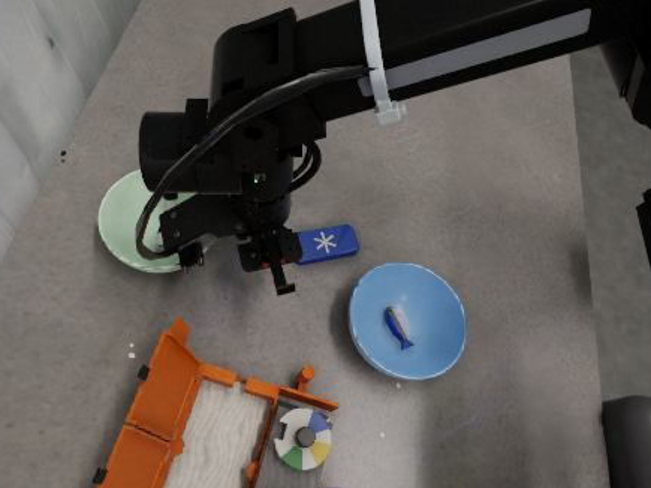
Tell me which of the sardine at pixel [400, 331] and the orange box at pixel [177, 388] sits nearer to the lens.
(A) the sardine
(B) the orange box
B
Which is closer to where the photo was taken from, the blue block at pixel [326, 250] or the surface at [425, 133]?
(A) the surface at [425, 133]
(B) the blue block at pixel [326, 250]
B
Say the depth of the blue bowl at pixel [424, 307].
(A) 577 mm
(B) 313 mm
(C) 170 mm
A
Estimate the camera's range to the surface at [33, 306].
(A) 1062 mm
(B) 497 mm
B
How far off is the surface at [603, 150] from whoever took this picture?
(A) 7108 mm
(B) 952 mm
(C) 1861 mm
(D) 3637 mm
C
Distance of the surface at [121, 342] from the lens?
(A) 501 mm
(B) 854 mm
A
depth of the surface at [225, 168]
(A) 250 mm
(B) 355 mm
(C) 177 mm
B
